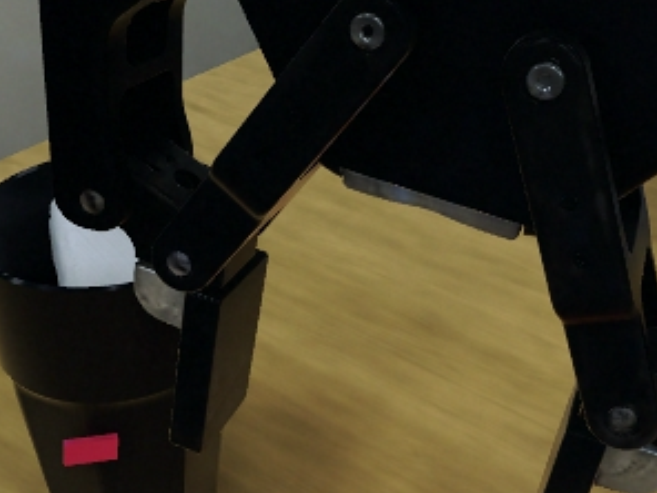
Between the spot at pixel (x=575, y=414) and the spot at pixel (x=476, y=236), what's closest to the camera?

Pretty sure it's the spot at pixel (x=575, y=414).

Which of these two is further from the camera: the spot at pixel (x=374, y=109), the spot at pixel (x=125, y=136)?

The spot at pixel (x=125, y=136).

Estimate how far from the lens the spot at pixel (x=427, y=107) is. (in centimeters) Roughly is fine.

It's about 14 cm away.

